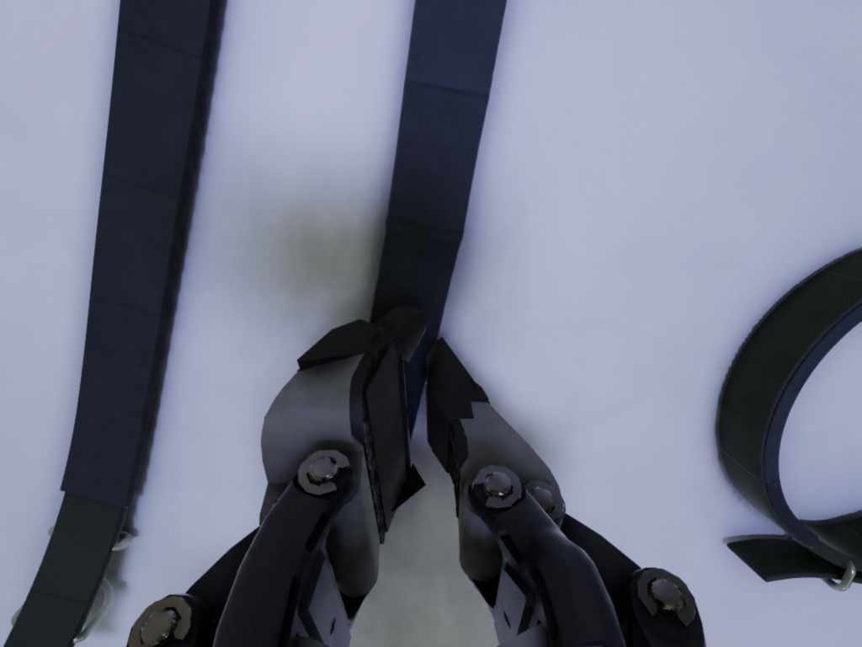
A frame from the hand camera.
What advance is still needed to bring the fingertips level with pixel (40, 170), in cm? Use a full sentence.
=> Looking down the gripper's axis, the fingertips are behind pixel (40, 170) by 2.7 cm.
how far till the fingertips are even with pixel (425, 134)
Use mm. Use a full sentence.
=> The approach-axis offset between the TCP and pixel (425, 134) is 21 mm.
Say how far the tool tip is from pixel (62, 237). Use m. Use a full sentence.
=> Pixel (62, 237) is located 0.109 m from the end effector's fingertips.
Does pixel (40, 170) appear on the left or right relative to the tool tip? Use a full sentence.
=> Pixel (40, 170) lies to the gripper's left.
